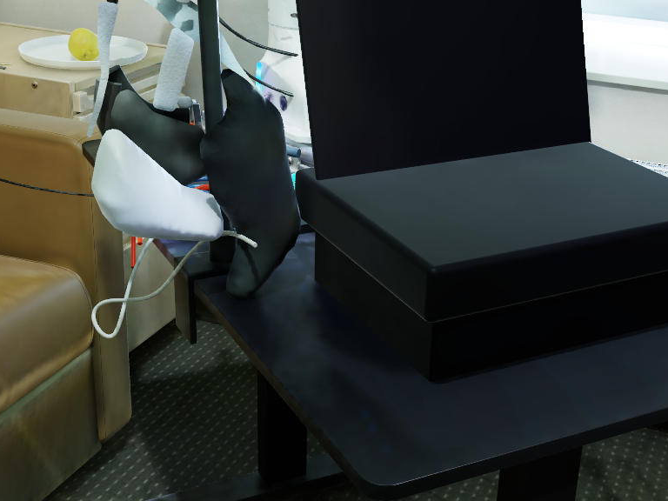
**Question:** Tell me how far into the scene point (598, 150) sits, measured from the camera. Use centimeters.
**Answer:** 123.8 cm

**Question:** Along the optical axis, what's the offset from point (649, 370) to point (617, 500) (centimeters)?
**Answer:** 103.5 cm

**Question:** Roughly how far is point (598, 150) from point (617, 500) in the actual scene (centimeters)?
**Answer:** 104.7 cm

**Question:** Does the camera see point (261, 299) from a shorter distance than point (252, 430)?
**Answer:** yes

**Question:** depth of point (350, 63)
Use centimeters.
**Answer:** 112.4 cm

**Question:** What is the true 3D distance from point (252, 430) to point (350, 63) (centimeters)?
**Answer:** 127.1 cm

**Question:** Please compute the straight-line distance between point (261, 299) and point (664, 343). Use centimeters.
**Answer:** 43.1 cm

